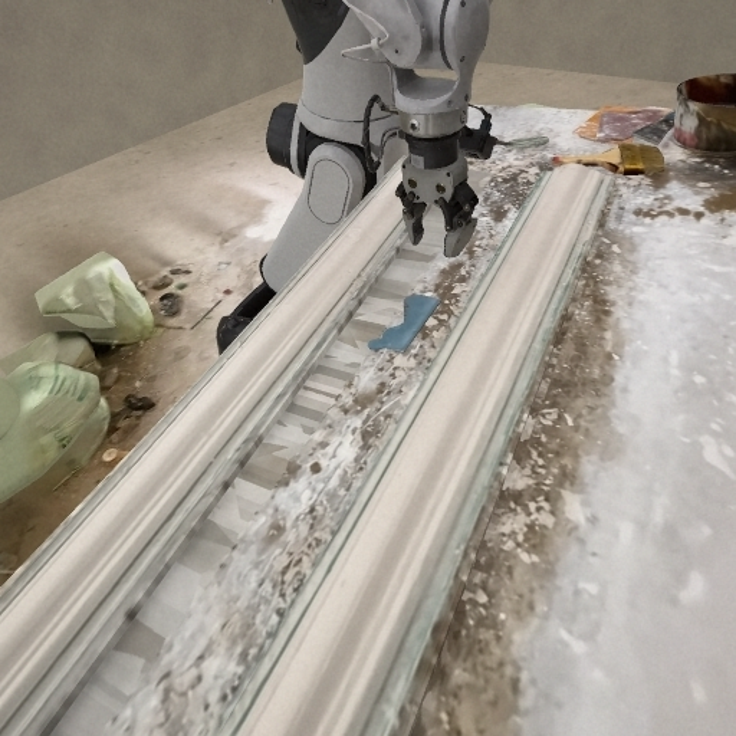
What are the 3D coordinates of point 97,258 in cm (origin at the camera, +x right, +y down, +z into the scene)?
(-105.7, -42.9, 204.1)

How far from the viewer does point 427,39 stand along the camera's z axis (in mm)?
489

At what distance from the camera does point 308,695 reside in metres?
0.37

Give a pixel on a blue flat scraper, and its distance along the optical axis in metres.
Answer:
(421, 308), 0.712 metres

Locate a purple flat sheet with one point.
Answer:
(624, 121)

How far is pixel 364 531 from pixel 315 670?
0.12m

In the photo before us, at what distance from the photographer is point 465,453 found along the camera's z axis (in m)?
0.51

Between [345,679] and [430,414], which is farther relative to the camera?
[430,414]

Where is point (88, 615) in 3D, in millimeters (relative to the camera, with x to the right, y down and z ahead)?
(-237, 210, 444)

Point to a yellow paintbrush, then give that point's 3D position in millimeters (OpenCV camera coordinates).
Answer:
(637, 154), at (480, -380, 932)

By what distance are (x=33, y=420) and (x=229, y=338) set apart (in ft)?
2.15

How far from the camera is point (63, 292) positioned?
1.94 m

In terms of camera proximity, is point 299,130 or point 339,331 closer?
point 339,331

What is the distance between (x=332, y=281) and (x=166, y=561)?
0.43 meters

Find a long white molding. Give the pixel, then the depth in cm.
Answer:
(495, 357), 59.3 cm

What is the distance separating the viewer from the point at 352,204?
115.7 centimetres

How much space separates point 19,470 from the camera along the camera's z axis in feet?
4.87

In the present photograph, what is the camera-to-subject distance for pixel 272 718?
0.36 metres

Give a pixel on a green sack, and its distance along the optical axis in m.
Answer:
[58,414], 1.547 m

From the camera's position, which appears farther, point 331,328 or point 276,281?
point 276,281

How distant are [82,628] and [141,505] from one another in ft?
0.37

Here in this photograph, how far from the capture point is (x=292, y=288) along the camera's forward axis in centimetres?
76.6
